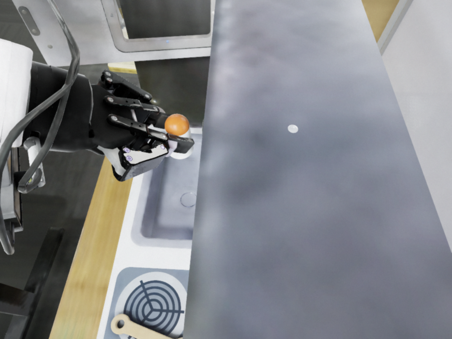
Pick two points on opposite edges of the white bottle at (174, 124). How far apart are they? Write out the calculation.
True size ≈ 2.8 cm
Endpoints: (165, 123), (189, 126)
Apparent size = √((189 − 165)² + (126 − 123)²) = 24 px
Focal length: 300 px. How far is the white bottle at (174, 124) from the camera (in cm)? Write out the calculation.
Distance from the camera = focal length × true size ÷ apparent size = 300 × 2.8 ÷ 24 = 35.0 cm
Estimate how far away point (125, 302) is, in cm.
48.5
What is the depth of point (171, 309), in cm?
48.3
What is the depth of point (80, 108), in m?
0.26
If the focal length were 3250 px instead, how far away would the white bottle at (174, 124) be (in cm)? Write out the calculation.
Distance from the camera = focal length × true size ÷ apparent size = 3250 × 2.8 ÷ 24 = 379.2 cm
